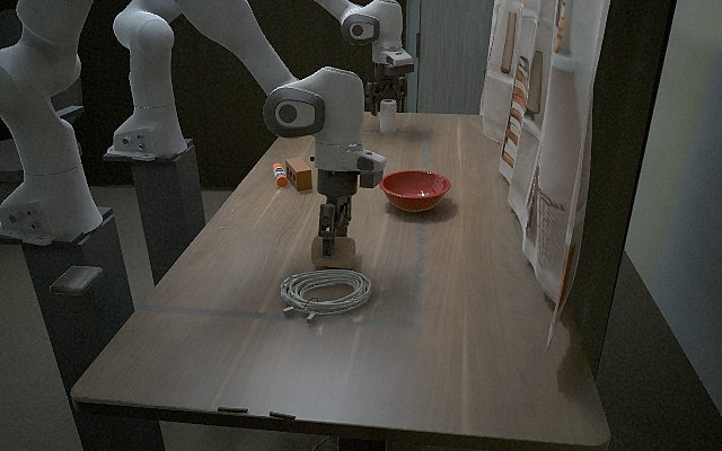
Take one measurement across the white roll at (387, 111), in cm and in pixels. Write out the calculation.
Actual size ≈ 10.8 cm
Edges: (387, 99), (387, 134)
Apparent size = 134 - 99 = 35 px
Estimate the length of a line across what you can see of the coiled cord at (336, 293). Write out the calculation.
Actual size ≈ 15.2 cm
Edges: (284, 301), (371, 289)
Apparent size = √((371 - 284)² + (301 - 289)²) = 88 px
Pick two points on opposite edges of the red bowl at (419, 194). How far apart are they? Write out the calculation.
Actual size ≈ 14.5 cm
Edges: (383, 191), (447, 191)
Apparent size = 447 - 383 = 64 px
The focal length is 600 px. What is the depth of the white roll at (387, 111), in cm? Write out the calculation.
Depth = focal length · actual size / apparent size = 600 · 10.8 / 35 = 185.1 cm
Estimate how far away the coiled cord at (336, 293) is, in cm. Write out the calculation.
Depth = focal length · actual size / apparent size = 600 · 15.2 / 88 = 103.6 cm
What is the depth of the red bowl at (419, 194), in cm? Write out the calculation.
Depth = focal length · actual size / apparent size = 600 · 14.5 / 64 = 135.9 cm
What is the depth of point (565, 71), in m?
0.831
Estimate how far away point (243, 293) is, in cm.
107.5
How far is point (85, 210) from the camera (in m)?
1.280
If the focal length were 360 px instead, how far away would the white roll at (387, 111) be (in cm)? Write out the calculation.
Depth = focal length · actual size / apparent size = 360 · 10.8 / 35 = 111.1 cm
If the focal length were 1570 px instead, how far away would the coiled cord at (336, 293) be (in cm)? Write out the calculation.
Depth = focal length · actual size / apparent size = 1570 · 15.2 / 88 = 271.2 cm
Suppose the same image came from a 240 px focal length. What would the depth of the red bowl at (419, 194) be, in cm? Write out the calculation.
Depth = focal length · actual size / apparent size = 240 · 14.5 / 64 = 54.4 cm
